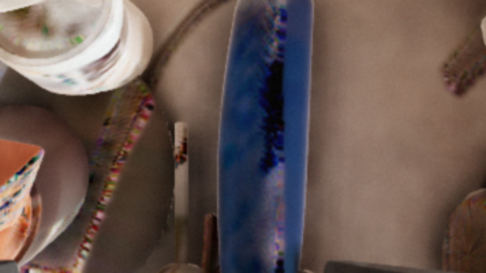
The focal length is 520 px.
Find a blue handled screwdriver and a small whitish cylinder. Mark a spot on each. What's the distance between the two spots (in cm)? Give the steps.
Blue handled screwdriver: at (265, 55), depth ≈ 12.9 cm
Small whitish cylinder: at (98, 32), depth ≈ 10.1 cm
Gap in the image plane ≈ 3.7 cm
Depth gap = 12.9 - 10.1 = 2.8 cm
Total distance = √(gap in the image plane² + depth gap²) = √(3.7² + 2.8²) = 4.6 cm
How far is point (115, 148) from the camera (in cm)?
14.6
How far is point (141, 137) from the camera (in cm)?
14.7
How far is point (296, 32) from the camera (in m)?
0.131
